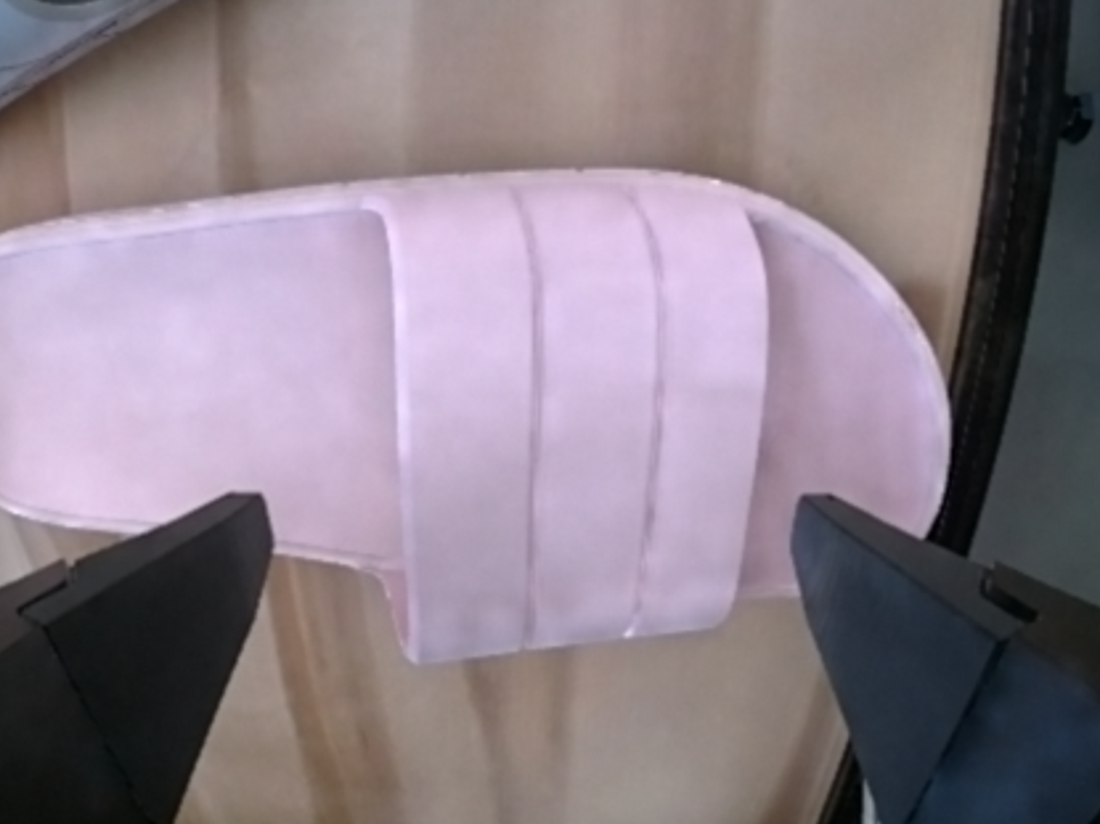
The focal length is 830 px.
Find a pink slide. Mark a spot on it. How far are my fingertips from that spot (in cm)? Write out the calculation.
Where the fingertips would meet: pixel (527, 507), depth ~ 12.2 cm
Pink slide: pixel (351, 388), depth ~ 17.8 cm
Forward = object depth - fingertip depth = 17.8 - 12.2 = 5.6 cm
Right of the fingertips ~ -3.9 cm
Down from the fingertips ~ -2.0 cm
Straight-line distance = sqrt(forward**2 + right**2 + down**2) = sqrt(5.6**2 + (-3.9)**2 + (-2.0)**2) = 7.1 cm
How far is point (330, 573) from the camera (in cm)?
22.7
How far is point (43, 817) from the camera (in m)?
0.06
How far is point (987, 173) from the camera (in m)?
0.18
